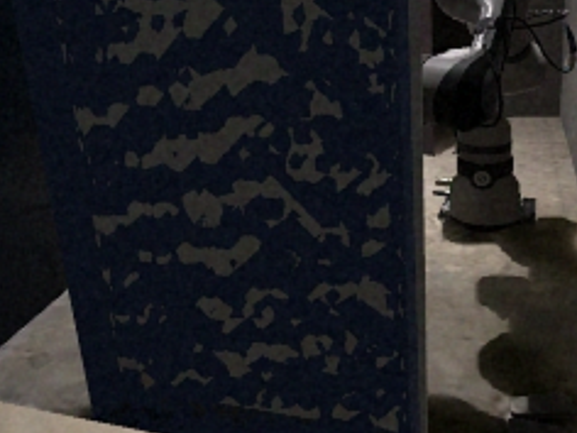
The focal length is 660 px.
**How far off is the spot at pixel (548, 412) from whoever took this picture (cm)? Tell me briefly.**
Looks like 100.3cm.

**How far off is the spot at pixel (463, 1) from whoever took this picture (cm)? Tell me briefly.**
Looks like 99.9cm.

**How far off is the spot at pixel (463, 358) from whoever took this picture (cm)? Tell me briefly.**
Looks like 114.5cm.

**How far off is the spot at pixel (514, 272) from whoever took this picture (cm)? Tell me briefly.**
Looks like 139.3cm.

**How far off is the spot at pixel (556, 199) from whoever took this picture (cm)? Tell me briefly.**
Looks like 171.6cm.

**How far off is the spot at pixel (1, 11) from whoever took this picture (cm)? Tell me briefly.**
Looks like 116.7cm.

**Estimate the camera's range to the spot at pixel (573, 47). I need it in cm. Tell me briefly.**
About 117.7cm from the camera.

